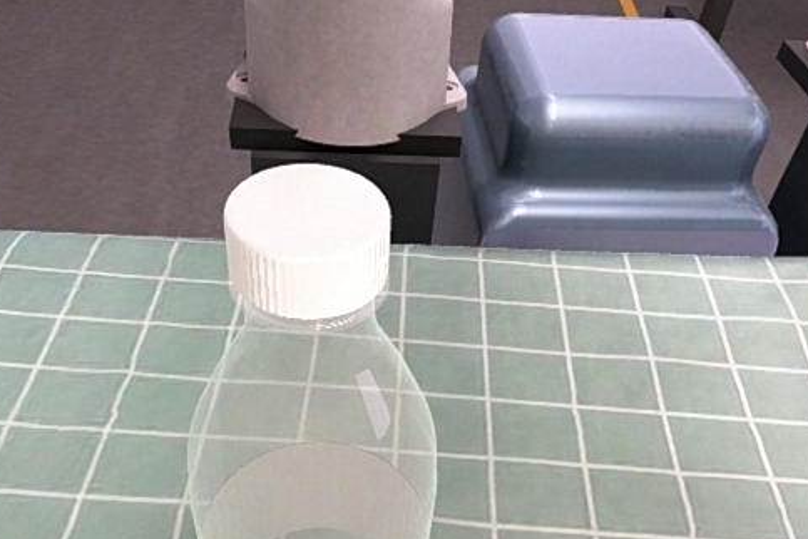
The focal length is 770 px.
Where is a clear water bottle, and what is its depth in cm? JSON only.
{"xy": [333, 464], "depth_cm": 15.8}
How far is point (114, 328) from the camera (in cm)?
42.7
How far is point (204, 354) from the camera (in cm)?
41.8
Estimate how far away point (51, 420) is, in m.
0.38
